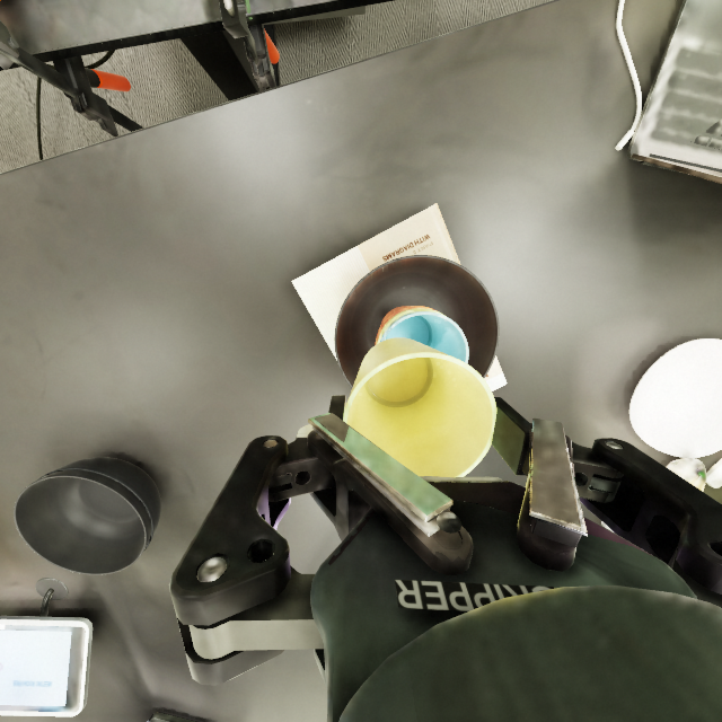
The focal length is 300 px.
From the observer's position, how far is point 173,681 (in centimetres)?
63.6

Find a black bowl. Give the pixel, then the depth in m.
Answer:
(120, 533), 0.478 m

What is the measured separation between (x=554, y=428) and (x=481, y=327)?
0.244m

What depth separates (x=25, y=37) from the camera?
0.303m

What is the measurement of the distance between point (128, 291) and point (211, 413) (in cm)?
19.6

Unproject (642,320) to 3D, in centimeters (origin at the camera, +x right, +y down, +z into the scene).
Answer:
(39.5, -5.6, 42.6)

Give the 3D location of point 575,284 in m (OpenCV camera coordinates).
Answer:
(0.289, -0.102, 0.408)

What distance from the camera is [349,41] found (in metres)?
0.899

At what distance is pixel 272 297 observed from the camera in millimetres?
404

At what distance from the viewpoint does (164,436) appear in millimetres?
462

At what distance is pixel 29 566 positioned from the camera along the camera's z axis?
53.3 cm

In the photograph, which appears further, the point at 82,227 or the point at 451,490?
the point at 82,227

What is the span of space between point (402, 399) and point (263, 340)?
0.258 metres

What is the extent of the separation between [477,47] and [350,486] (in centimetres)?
46.5

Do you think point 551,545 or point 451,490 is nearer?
point 551,545

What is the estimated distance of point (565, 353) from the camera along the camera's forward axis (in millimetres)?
438

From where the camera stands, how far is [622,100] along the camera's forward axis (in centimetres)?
34.7

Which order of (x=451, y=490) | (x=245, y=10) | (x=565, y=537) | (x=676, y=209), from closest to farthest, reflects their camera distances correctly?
(x=565, y=537), (x=451, y=490), (x=245, y=10), (x=676, y=209)
